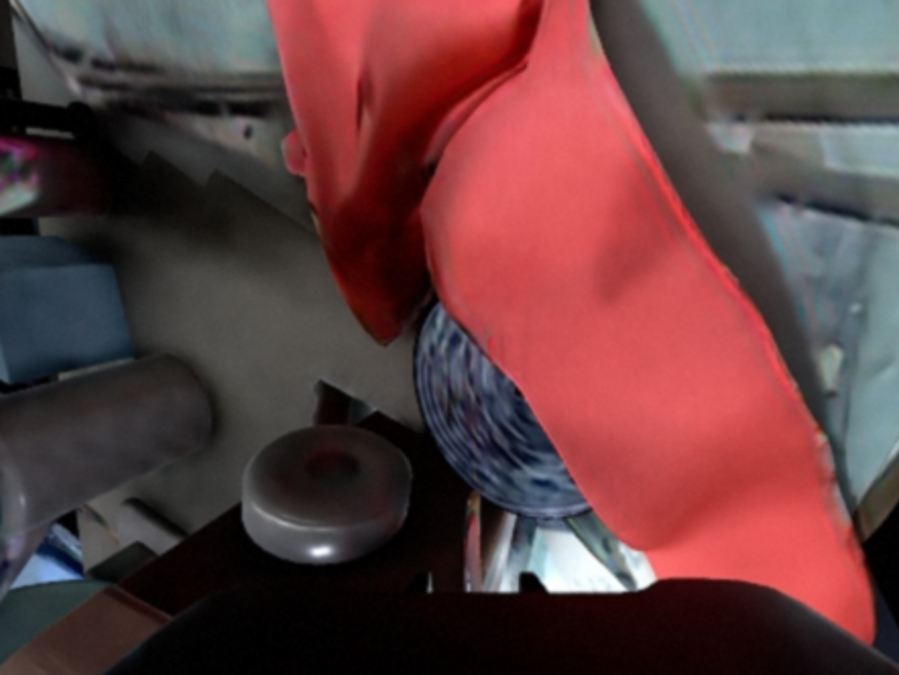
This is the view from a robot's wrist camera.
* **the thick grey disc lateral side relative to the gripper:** left
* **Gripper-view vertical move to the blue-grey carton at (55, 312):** up
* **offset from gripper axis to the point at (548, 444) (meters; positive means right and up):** +0.027, +0.020
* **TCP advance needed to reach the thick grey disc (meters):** 0.044
